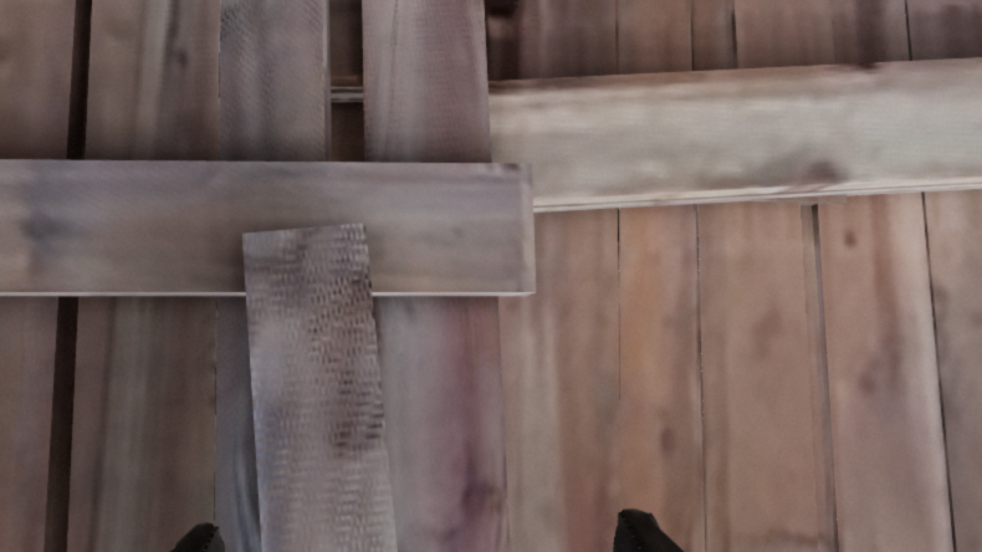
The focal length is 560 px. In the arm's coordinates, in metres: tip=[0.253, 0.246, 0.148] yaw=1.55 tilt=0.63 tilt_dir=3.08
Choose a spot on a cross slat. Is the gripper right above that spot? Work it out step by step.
Cross slat: pixel (971, 119)
Where the gripper would land: (413, 429)
Error right in the picture ≈ 0.273 m
Error up in the picture ≈ 0.132 m
Picture right, in the arm's axes = (cos(yaw), sin(yaw)) = (cos(1.55), sin(1.55)) = (0.021, 1.000)
Picture up, in the arm's axes = (-sin(yaw), cos(yaw)) = (-1.000, 0.021)
Move = error right · picture right + error up · picture up = 0.273 · (0.021, 1.000) + 0.132 · (-1.000, 0.021) = (-0.126, 0.276) m
Target = tip + move = (0.253, 0.246) + (-0.126, 0.276) = (0.127, 0.522) m
Distance to move = √((-0.126)² + 0.276²) = 0.303 m
Lined up (within 0.02 m)? 0.303 ≥ 0.02, so no
